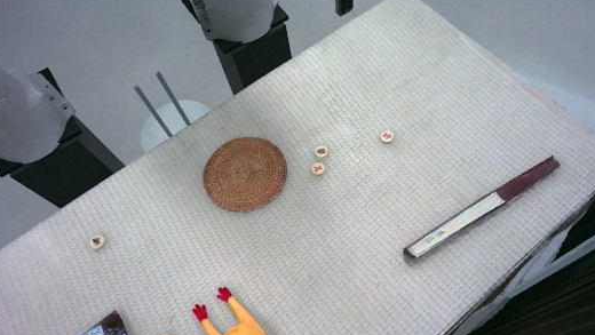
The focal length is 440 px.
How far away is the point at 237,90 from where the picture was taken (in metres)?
1.19

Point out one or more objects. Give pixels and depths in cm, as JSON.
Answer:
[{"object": "round brown woven mat", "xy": [237, 174], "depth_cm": 82.4}]

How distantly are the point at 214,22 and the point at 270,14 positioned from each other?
12.6 cm

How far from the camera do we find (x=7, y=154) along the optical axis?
0.88 m

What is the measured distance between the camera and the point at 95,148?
1.02 metres

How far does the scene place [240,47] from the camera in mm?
979

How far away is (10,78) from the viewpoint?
0.81 m

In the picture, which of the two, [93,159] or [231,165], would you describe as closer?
[231,165]

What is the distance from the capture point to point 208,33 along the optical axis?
0.99 m

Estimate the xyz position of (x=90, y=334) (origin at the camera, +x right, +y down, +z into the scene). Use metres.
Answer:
(-0.319, 0.259, 0.691)

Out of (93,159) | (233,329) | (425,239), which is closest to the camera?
(233,329)

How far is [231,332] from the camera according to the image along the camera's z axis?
0.64 meters

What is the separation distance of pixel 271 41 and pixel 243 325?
633mm

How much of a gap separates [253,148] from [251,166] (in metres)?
0.04

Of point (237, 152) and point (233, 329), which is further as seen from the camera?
point (237, 152)

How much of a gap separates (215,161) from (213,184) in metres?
0.05

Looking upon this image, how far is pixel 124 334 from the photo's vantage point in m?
0.70

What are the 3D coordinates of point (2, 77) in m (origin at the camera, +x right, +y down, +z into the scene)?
(-0.502, -0.154, 0.784)
